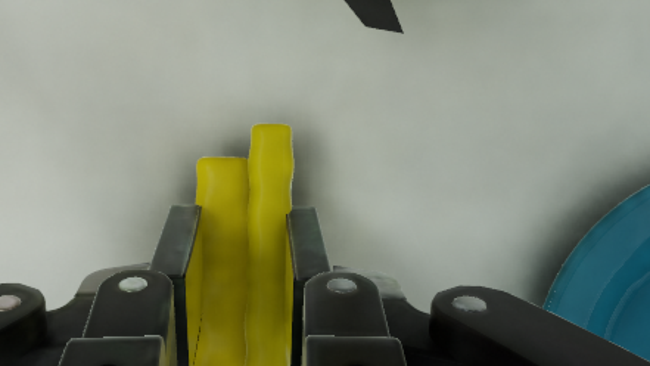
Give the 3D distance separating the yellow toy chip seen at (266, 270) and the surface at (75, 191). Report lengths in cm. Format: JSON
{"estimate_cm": 5.2}
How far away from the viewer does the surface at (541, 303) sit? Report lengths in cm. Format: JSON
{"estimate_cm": 17.1}
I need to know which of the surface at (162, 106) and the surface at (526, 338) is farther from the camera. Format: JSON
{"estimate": "surface at (162, 106)"}
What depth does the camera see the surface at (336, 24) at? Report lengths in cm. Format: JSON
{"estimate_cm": 16.6}
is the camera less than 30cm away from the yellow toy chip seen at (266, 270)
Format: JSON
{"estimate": true}
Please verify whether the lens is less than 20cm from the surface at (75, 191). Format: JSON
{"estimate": true}
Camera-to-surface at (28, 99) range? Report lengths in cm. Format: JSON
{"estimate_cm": 15.9}
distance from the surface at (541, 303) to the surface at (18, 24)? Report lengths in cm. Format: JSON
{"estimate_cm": 14.1}
